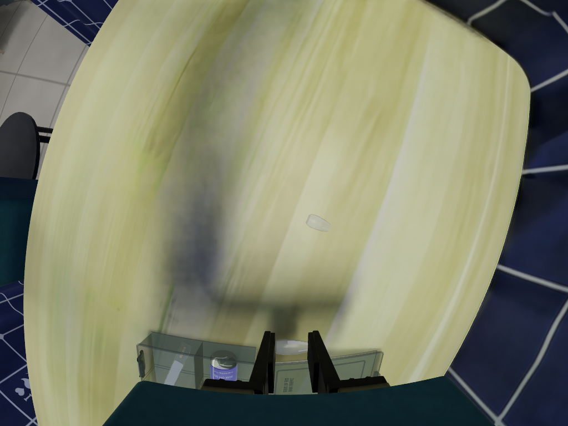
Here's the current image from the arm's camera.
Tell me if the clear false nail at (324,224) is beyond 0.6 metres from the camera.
No.
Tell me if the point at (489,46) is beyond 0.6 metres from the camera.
No.
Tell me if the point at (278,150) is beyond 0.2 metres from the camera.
Yes.
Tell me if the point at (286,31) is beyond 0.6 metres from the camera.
No.
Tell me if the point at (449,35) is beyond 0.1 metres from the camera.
Yes.
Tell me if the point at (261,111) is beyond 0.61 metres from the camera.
No.
